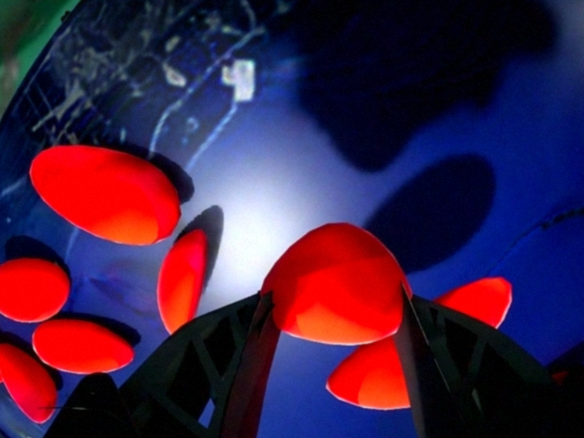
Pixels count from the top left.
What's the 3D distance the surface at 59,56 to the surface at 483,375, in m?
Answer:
0.237 m.
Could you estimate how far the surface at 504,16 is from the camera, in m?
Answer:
0.128 m.
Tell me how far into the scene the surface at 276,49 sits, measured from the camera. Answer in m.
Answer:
0.145 m.
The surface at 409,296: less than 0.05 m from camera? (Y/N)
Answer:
N.
